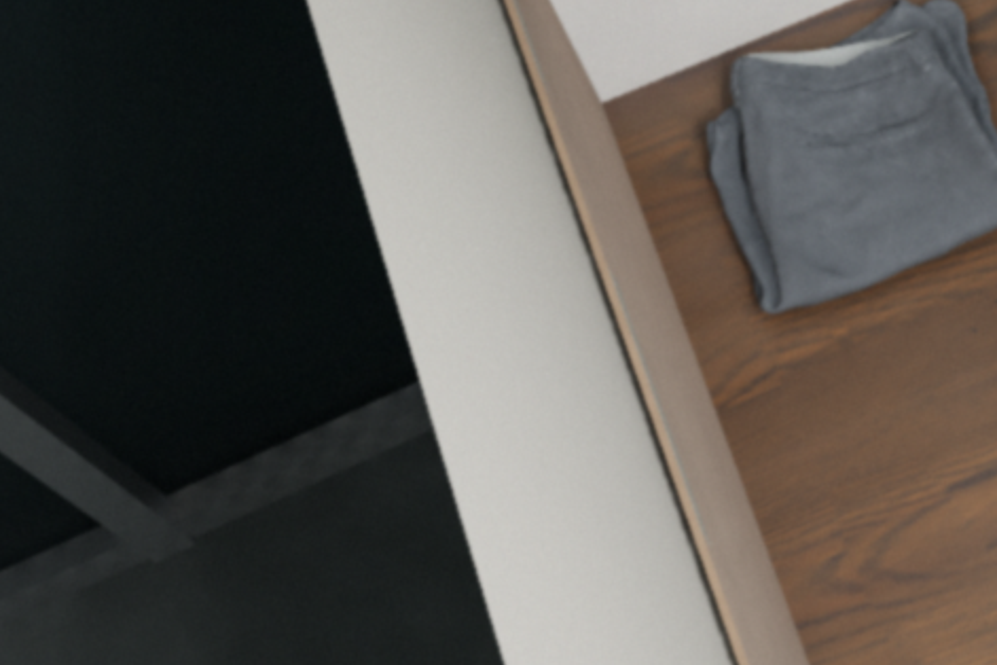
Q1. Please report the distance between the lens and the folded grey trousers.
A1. 2.18 m

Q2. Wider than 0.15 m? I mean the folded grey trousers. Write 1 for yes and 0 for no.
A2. 1

